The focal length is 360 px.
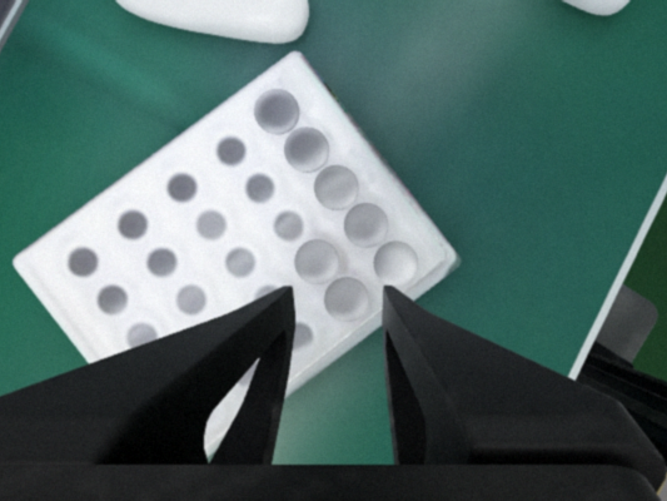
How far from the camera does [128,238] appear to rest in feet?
0.548

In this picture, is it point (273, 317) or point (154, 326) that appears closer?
point (273, 317)

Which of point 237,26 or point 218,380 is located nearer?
point 218,380

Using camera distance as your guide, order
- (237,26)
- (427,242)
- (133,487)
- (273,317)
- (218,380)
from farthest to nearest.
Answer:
(237,26) → (427,242) → (273,317) → (218,380) → (133,487)

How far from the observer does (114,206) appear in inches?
6.59

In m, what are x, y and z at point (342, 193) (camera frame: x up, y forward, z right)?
(0.025, 0.160, 0.004)

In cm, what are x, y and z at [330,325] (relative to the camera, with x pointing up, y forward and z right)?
(-3.3, 16.2, -0.1)

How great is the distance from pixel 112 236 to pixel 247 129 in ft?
0.249

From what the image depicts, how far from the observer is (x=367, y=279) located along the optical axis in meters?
0.162

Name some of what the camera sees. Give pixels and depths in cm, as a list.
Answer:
- round grey disc [346, 301]: 16.0 cm
- white tray [139, 288]: 16.7 cm

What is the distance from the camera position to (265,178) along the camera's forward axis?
16.4 cm

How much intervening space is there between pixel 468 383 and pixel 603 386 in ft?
2.185

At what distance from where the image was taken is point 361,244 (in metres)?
0.159

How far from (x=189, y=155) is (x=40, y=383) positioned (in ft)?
0.443

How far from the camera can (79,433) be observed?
0.037m

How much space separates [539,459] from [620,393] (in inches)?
25.35

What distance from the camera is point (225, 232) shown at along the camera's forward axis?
0.165 m

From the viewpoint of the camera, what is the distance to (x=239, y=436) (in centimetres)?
8.7
